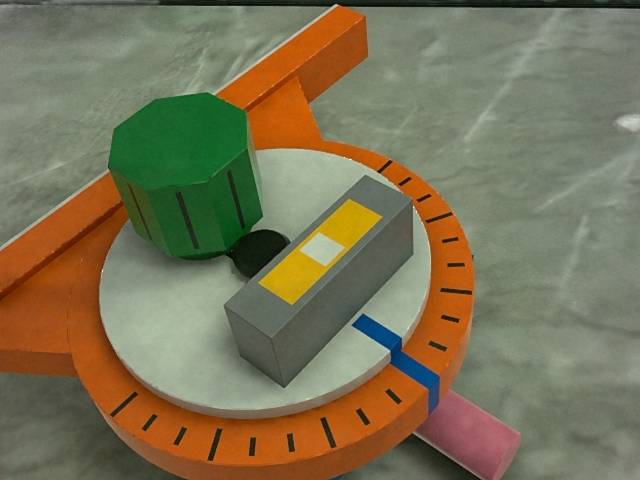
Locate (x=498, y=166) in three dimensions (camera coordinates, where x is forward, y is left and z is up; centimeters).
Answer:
(26.1, -6.1, 2.5)

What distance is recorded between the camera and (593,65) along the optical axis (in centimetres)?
29.2

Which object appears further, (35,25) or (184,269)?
(35,25)

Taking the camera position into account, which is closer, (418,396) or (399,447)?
(418,396)

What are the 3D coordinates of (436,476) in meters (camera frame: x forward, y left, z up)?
(0.191, -0.029, -0.059)

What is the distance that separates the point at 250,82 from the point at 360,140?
6.3 cm

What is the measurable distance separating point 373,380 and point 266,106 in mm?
97

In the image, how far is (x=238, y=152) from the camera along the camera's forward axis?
6.27 inches

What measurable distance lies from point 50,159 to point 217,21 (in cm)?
10.1

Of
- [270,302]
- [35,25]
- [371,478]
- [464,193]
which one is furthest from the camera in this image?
[35,25]

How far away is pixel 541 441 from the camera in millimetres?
194

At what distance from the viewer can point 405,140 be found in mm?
274

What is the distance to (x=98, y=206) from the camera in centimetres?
19.7

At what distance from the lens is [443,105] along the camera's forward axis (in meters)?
0.285

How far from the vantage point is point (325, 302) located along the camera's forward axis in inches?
5.88

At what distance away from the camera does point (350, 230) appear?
15.5 centimetres

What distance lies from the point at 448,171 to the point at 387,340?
11.7 centimetres
